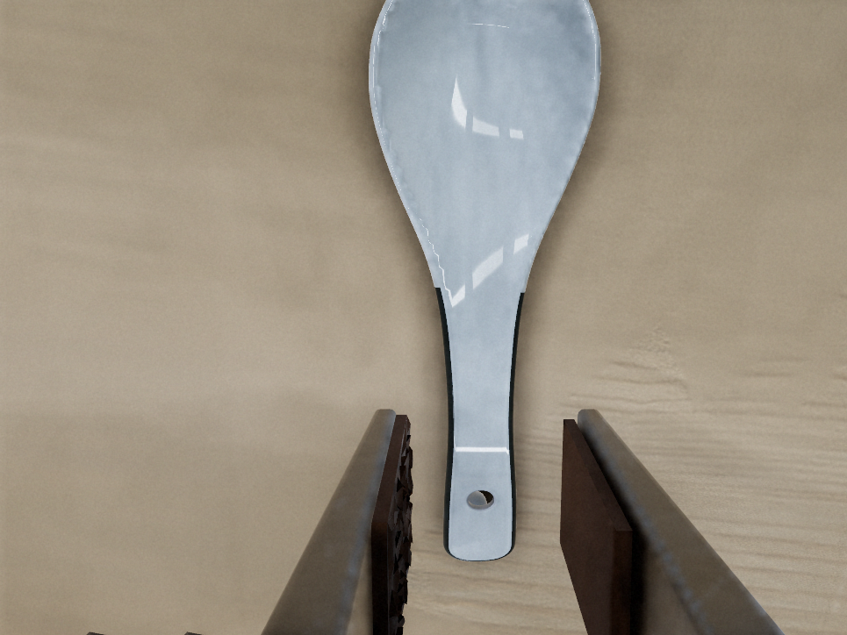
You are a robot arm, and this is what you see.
Am I, at my fingertips, closer than 11 centimetres to the white soup spoon at x=462, y=107? Yes or no?
Answer: Yes.
Checking: how far is the point at x=511, y=125 from my camera right now? Answer in centimetres. No need to be exact. Say it as you would aloud.
Answer: Sixteen centimetres.
depth from camera for the point at x=484, y=472
Answer in centimetres. No need to be exact. Say it as you would aloud.
Answer: Seventeen centimetres.
how much do i slide the jaws over and up or down so they're lined up on the point at x=511, y=125
Answer in centimetres. No need to be exact. Say it as you would aloud.
Answer: One centimetre to the right / seven centimetres up.
If the end effector travels 6 centimetres straight along where it's pointed, does it stop short of the point at x=493, y=15? Yes or no?
Answer: No.
Shift needed to aim at the point at x=493, y=15, excluding any forward motion? Answer in centimetres. No need to be exact. Say it as you would aloud.
Answer: Zero centimetres to the right / nine centimetres up.
